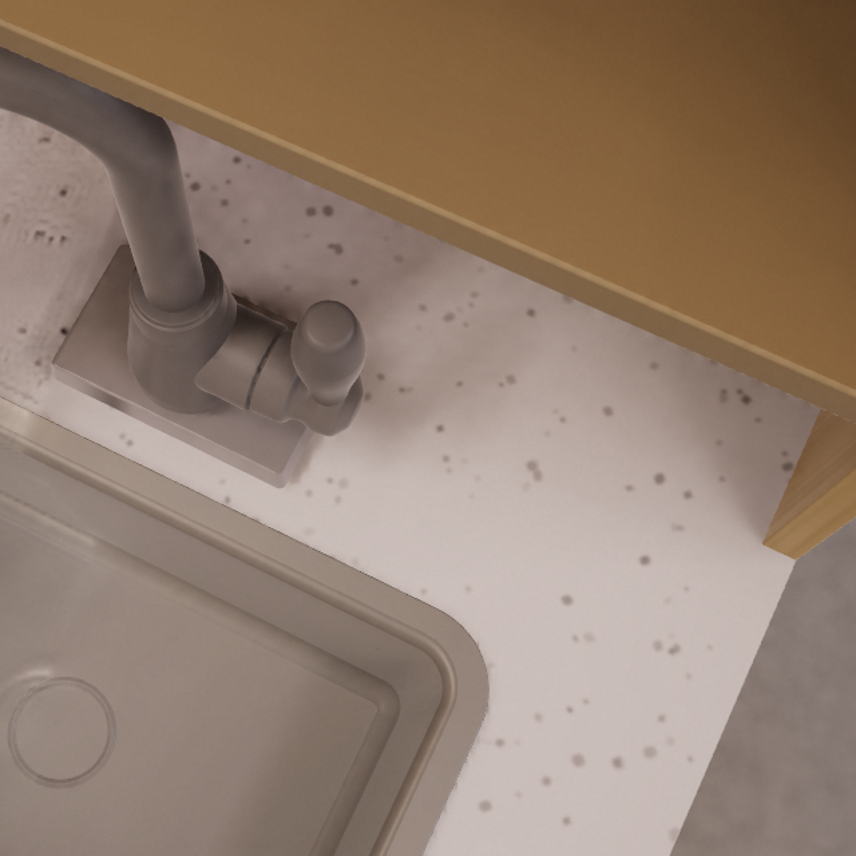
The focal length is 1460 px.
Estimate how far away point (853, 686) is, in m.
1.05
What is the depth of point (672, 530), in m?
0.48
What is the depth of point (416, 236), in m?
0.52
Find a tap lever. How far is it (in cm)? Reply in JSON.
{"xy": [320, 357], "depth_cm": 40.8}
